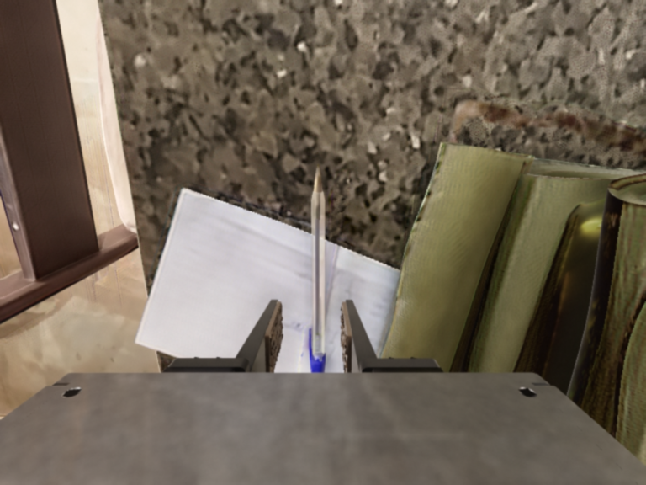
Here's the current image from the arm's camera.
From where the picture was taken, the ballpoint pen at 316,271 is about 21.2cm away.
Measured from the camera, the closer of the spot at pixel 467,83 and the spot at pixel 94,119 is the spot at pixel 467,83.
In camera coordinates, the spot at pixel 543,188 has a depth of 16.5cm.
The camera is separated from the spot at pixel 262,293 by 22.7cm.
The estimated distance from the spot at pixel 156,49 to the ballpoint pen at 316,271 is 15.1cm.
